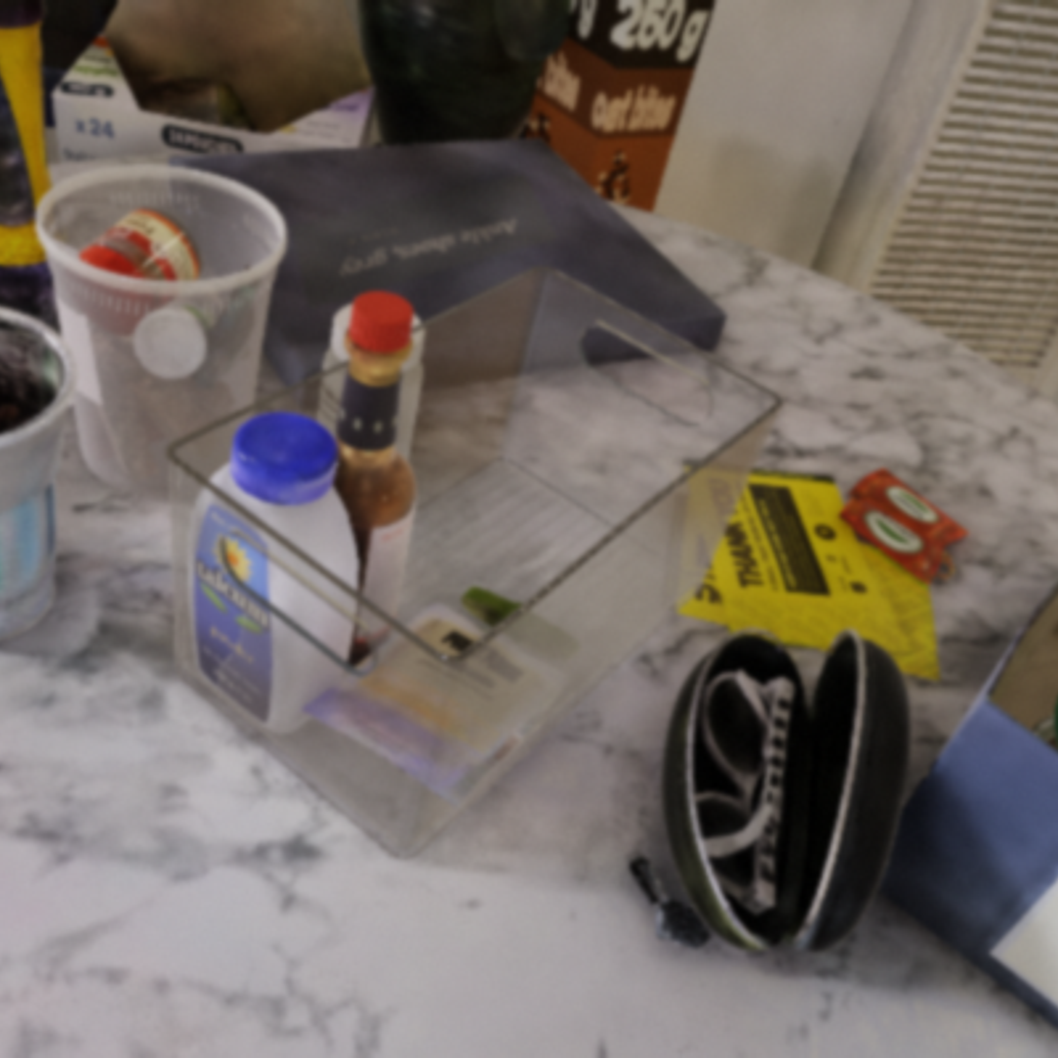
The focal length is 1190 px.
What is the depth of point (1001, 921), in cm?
48.0
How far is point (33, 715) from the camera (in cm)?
50.8
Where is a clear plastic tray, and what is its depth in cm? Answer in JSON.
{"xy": [485, 445], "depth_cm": 67.3}
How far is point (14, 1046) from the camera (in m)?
0.407
